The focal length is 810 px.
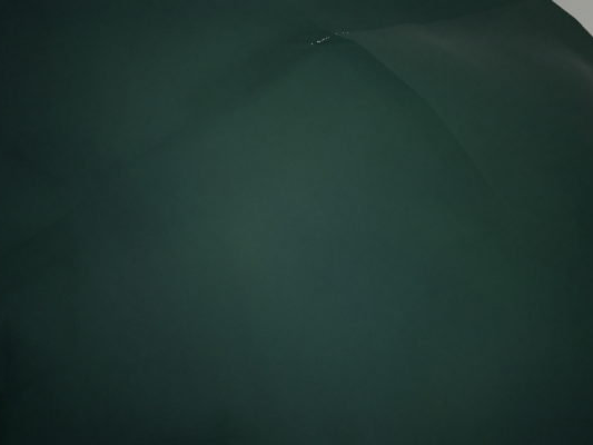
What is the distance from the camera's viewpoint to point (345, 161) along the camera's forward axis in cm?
12.7

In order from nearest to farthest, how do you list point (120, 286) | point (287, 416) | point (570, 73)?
point (287, 416)
point (120, 286)
point (570, 73)

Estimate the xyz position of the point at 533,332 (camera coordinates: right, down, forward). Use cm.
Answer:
(3.5, 1.6, 11.9)

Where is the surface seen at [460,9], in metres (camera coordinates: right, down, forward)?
(0.036, -0.047, 0.179)

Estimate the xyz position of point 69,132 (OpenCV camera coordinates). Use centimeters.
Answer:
(-3.8, -1.5, 13.3)

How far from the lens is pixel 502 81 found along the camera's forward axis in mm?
149

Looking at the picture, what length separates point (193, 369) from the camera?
116mm

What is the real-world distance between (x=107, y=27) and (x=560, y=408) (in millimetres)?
95

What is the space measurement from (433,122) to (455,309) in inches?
1.21

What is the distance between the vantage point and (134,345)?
0.401 feet

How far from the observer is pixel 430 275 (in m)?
0.12

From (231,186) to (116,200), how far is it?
2.0 centimetres

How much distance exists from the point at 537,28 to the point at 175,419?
0.13 m

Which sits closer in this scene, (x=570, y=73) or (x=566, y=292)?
(x=566, y=292)

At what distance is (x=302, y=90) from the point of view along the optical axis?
133 mm

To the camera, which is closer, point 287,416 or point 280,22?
point 287,416

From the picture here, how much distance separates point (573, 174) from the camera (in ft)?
0.45

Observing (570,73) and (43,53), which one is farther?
(570,73)

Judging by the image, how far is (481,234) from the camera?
12.6 cm

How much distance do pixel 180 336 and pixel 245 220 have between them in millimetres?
21

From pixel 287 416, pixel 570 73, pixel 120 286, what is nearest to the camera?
pixel 287 416

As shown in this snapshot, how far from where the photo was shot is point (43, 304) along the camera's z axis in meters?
0.13
